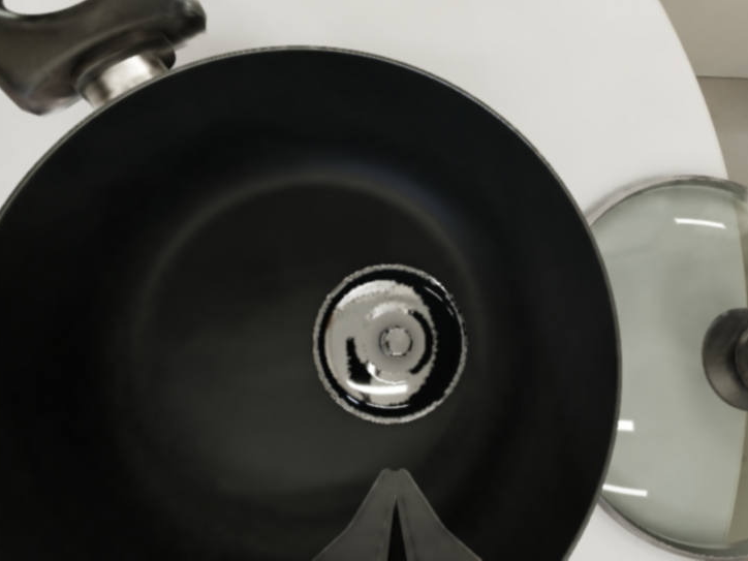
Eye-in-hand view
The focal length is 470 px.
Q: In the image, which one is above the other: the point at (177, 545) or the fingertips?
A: the fingertips
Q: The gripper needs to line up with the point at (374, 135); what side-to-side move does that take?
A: 1.0cm to the left
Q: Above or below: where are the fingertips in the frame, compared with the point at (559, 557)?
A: above
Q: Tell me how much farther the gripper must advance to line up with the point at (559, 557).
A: 2.6cm
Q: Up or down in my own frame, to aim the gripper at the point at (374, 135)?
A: up
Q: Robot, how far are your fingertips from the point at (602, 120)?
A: 30.9cm
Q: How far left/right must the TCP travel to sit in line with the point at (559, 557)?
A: 6.3cm to the right
